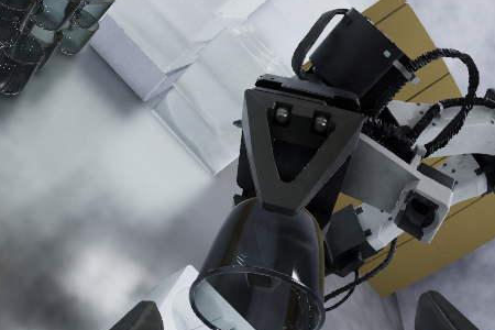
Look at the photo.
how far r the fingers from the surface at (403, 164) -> The gap is 0.139 metres.
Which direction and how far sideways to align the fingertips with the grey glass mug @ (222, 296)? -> Roughly 0.028 metres left.
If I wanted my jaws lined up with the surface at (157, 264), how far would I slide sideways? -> 0.123 metres left, approximately.
